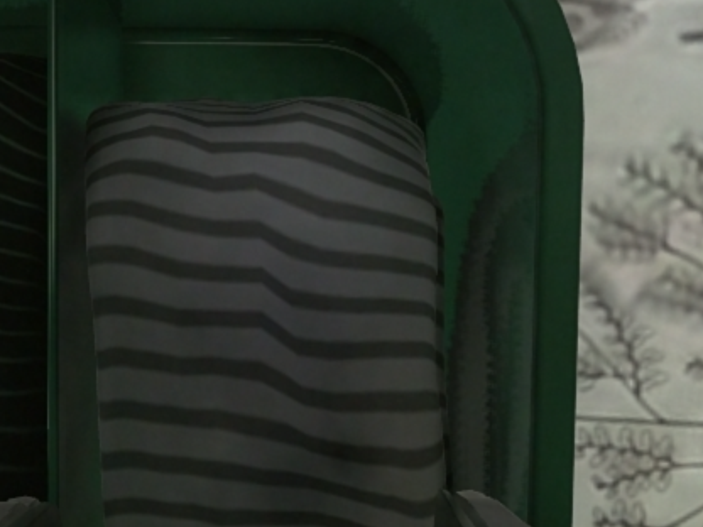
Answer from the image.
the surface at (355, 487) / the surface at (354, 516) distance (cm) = 0.4
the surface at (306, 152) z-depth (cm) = 16.9
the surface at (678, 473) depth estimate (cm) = 24.4
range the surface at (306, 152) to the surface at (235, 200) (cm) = 1.1
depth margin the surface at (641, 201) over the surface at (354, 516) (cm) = 7.1
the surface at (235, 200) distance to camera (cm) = 16.7
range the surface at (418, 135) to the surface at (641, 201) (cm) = 7.0
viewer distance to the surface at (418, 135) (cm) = 18.6
